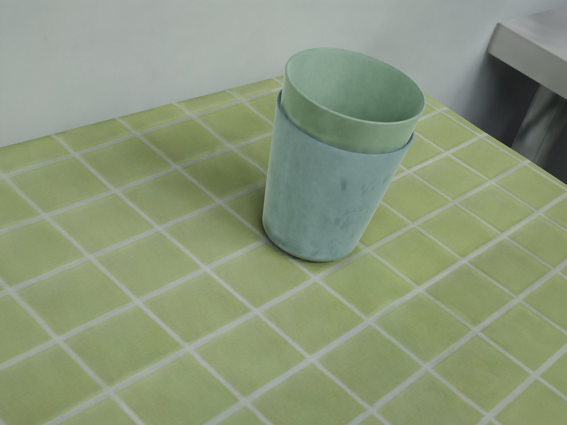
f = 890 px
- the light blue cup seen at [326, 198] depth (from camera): 466 millimetres.
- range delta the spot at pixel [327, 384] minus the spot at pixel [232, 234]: -75 millimetres.
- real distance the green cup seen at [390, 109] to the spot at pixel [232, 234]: 113 millimetres.
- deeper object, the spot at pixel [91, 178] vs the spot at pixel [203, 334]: The spot at pixel [91, 178].
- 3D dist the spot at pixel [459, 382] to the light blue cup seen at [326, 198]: 116 millimetres.
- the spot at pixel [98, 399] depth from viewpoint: 392 millimetres.
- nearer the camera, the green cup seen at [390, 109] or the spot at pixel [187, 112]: The green cup seen at [390, 109].
